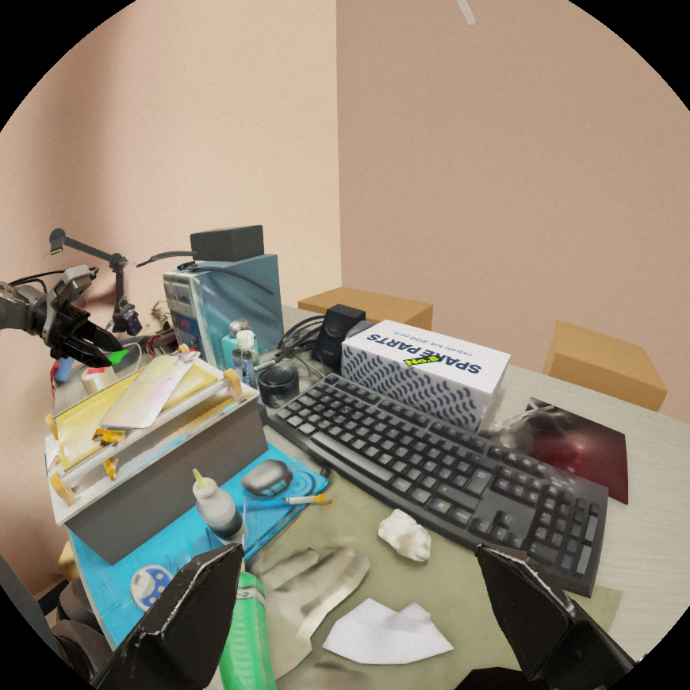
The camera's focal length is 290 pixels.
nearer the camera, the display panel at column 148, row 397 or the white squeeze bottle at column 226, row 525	The white squeeze bottle
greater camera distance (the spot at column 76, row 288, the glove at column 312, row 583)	The spot at column 76, row 288
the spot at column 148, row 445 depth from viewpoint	22cm
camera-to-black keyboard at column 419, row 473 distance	29cm
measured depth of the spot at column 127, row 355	57cm
